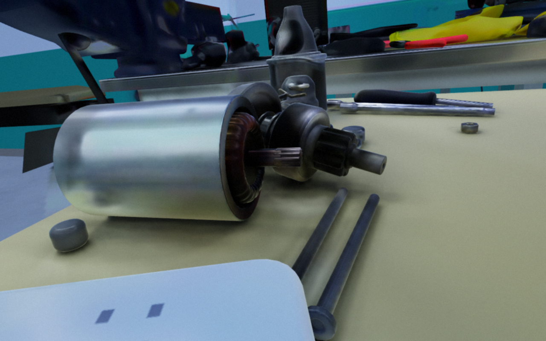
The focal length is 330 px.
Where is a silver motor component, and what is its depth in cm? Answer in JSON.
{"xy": [111, 177], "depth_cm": 15.7}
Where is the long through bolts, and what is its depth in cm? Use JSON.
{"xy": [328, 326], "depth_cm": 9.7}
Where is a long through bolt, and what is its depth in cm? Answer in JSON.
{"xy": [303, 265], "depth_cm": 12.4}
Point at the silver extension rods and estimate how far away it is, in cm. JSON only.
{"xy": [441, 110], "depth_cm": 34.8}
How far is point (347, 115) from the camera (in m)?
0.399
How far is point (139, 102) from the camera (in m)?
0.173
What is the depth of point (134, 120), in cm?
15.8
